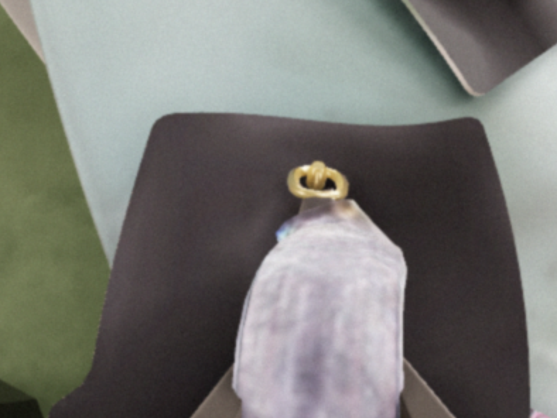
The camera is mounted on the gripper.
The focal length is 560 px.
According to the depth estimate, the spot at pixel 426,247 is 16.2 cm from the camera.
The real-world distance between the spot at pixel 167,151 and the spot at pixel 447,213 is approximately 9.5 cm.
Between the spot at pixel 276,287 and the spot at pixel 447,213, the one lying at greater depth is the spot at pixel 447,213.
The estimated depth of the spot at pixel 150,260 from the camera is 15.7 cm.
